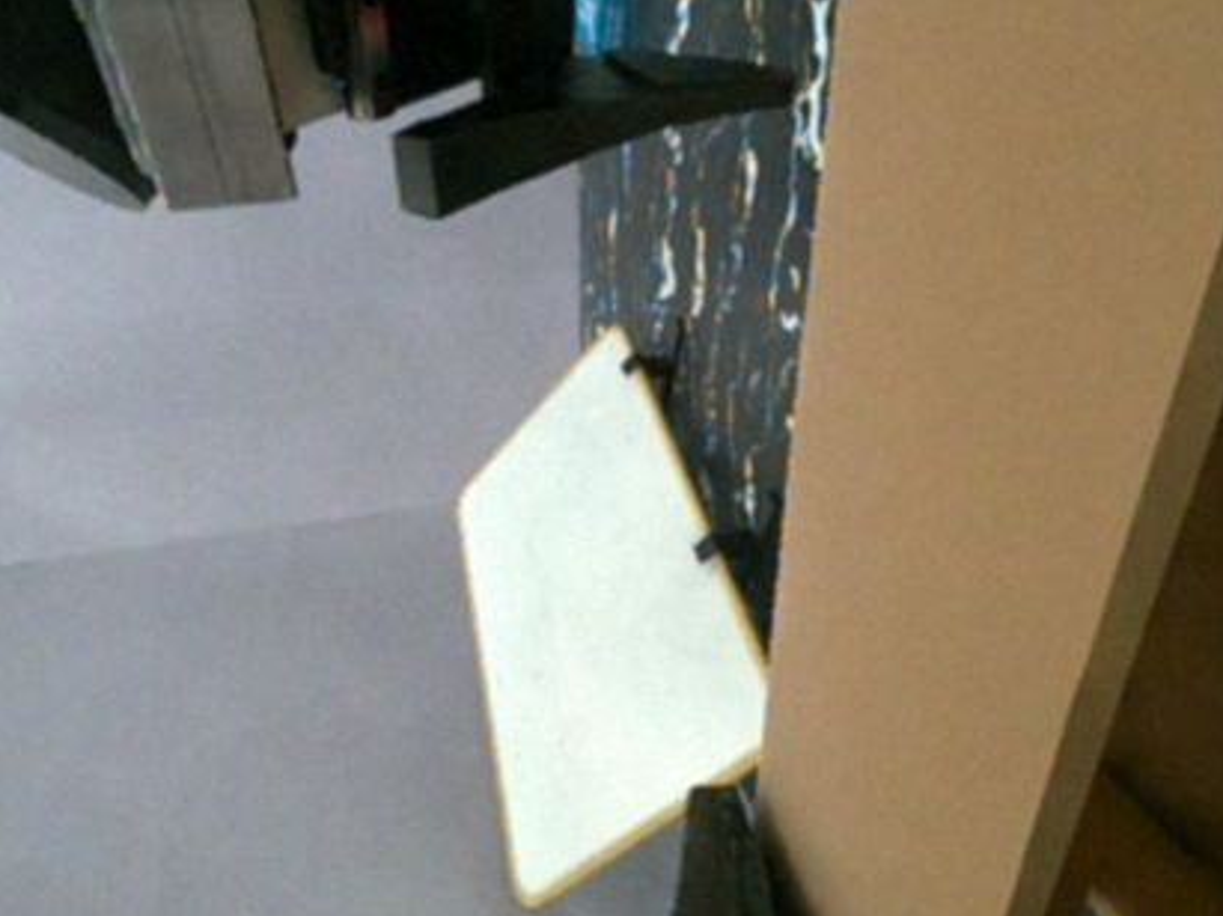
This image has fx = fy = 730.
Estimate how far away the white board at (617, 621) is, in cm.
45.6
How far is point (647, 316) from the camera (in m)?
0.534
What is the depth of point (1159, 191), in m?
0.019
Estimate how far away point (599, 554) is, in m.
0.449
